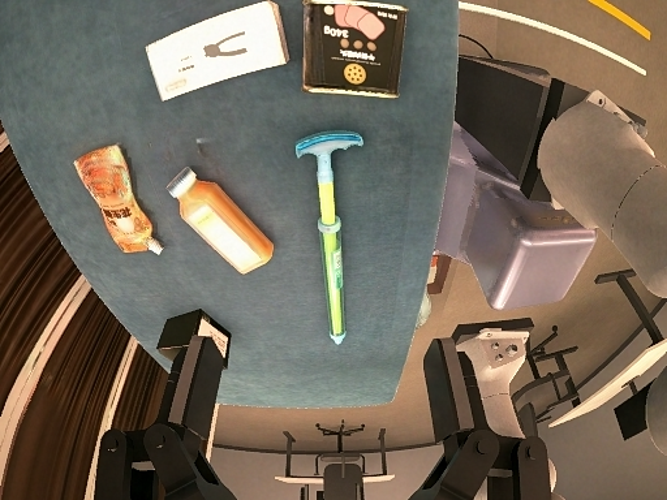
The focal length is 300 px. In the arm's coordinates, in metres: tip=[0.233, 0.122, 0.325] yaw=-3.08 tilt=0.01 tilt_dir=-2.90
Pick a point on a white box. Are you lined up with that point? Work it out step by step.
White box: pixel (181, 60)
Spot straight below the gripper: (327, 124)
Error right in the image ≈ -0.132 m
Error up in the image ≈ 0.094 m
Image right, in the arm's axes = (cos(yaw), sin(yaw)) = (cos(-3.08), sin(-3.08)) = (-0.998, -0.062)
Image up, in the arm's axes = (-sin(yaw), cos(yaw)) = (0.062, -0.998)
Move = error right × image right + error up × image up = -0.132 × (-0.998, -0.062) + 0.094 × (0.062, -0.998) = (0.138, -0.086) m
New position = tip + move = (0.233, 0.122) + (0.138, -0.086) = (0.371, 0.036) m
Length of the move = √(0.138² + (-0.086)²) = 0.163 m
Lined up (within 0.02 m)? 0.163 ≥ 0.02, so no
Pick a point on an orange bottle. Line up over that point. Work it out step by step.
Orange bottle: pixel (239, 242)
Spot straight below the gripper: (327, 124)
Error right in the image ≈ -0.116 m
Error up in the image ≈ -0.138 m
Image right, in the arm's axes = (cos(yaw), sin(yaw)) = (cos(-3.08), sin(-3.08)) = (-0.998, -0.062)
Image up, in the arm's axes = (-sin(yaw), cos(yaw)) = (0.062, -0.998)
Move = error right × image right + error up × image up = -0.116 × (-0.998, -0.062) + (-0.138) × (0.062, -0.998) = (0.107, 0.145) m
New position = tip + move = (0.233, 0.122) + (0.107, 0.145) = (0.340, 0.267) m
Length of the move = √(0.107² + 0.145²) = 0.180 m
Lined up before moving (within 0.02 m)? 0.180 ≥ 0.02, so no
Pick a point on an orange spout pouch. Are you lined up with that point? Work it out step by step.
Orange spout pouch: pixel (111, 199)
Spot straight below the gripper: (327, 124)
Error right in the image ≈ -0.313 m
Error up in the image ≈ -0.069 m
Image right, in the arm's axes = (cos(yaw), sin(yaw)) = (cos(-3.08), sin(-3.08)) = (-0.998, -0.062)
Image up, in the arm's axes = (-sin(yaw), cos(yaw)) = (0.062, -0.998)
Move = error right × image right + error up × image up = -0.313 × (-0.998, -0.062) + (-0.069) × (0.062, -0.998) = (0.308, 0.088) m
New position = tip + move = (0.233, 0.122) + (0.308, 0.088) = (0.541, 0.210) m
Length of the move = √(0.308² + 0.088²) = 0.320 m
Lined up (within 0.02 m)? 0.320 ≥ 0.02, so no
